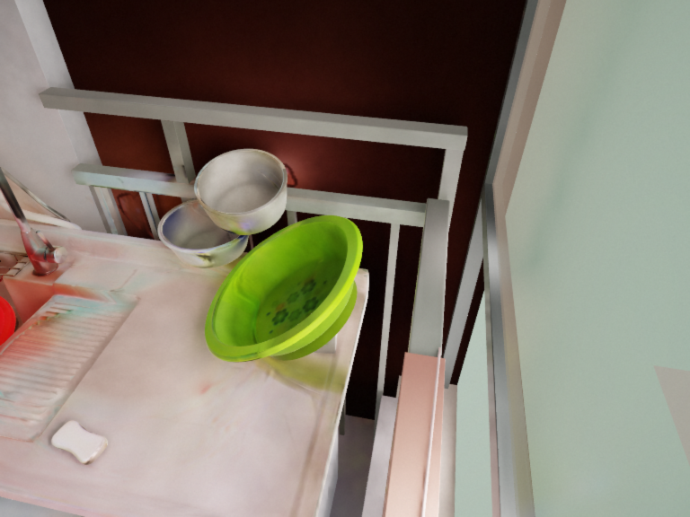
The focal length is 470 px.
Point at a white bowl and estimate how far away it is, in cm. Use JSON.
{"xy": [246, 181], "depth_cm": 113.9}
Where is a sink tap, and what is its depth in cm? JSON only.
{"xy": [39, 261], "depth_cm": 114.6}
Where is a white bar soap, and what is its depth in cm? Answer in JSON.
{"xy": [62, 439], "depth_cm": 81.0}
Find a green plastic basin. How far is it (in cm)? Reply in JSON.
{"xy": [274, 309], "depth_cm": 100.4}
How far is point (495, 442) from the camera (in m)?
0.612
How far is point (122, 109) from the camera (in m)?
1.043
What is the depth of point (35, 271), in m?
1.173
